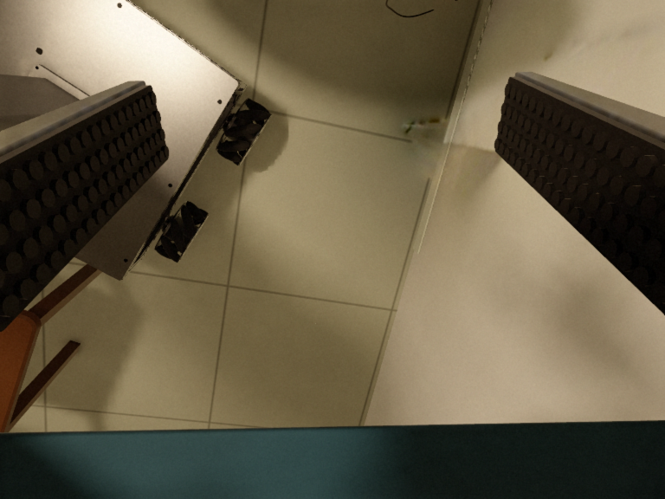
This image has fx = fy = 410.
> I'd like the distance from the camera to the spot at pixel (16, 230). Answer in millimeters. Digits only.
60
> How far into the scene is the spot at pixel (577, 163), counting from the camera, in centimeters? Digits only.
7.7
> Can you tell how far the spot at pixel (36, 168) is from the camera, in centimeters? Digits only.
6.4
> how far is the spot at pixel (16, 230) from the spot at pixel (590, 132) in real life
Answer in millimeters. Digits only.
95
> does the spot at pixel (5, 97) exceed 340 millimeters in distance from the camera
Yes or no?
yes
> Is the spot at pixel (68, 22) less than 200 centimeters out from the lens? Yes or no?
yes
